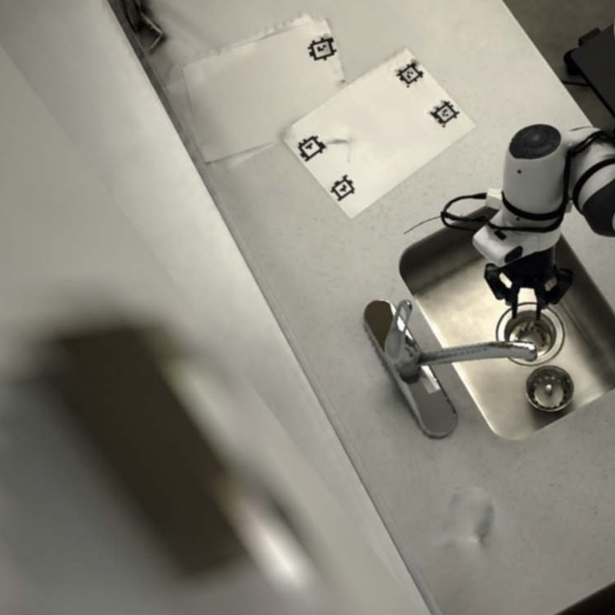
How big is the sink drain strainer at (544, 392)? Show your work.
True size ~ 8.3 cm
Edge pixels: (532, 405), (566, 371)
Size in pixels = sqrt((566 - 532)**2 + (405 - 371)**2) = 48 px
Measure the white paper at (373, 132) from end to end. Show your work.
True size ~ 27.8 cm
Edge pixels: (314, 177), (439, 84)
Size in pixels = sqrt((439 - 314)**2 + (177 - 84)**2) = 156 px
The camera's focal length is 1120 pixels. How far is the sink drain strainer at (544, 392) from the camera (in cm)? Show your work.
Distance from the camera = focal length * true size / size in pixels = 1120 * 8.3 / 48 = 193.7 cm
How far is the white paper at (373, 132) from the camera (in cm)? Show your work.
Distance from the camera = focal length * true size / size in pixels = 1120 * 27.8 / 156 = 199.6 cm
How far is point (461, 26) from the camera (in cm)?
202.6
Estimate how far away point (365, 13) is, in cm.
206.3
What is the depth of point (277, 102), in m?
2.02
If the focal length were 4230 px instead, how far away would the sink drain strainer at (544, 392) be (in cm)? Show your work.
Distance from the camera = focal length * true size / size in pixels = 4230 * 8.3 / 48 = 731.4 cm
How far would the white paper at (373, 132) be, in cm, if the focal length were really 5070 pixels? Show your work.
Distance from the camera = focal length * true size / size in pixels = 5070 * 27.8 / 156 = 903.5 cm
